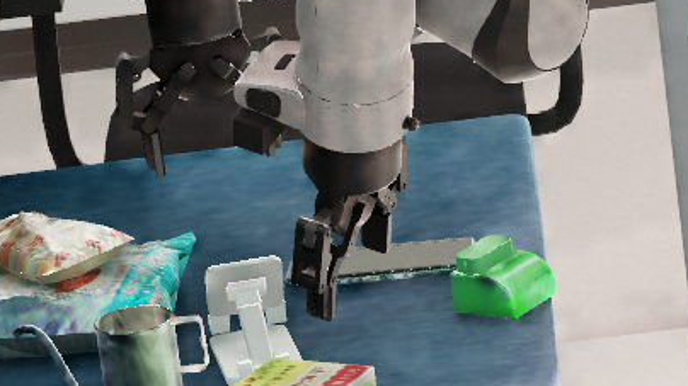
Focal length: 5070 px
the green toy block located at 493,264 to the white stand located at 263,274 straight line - 0.2 m
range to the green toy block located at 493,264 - 4.3 m
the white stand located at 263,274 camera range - 4.2 m
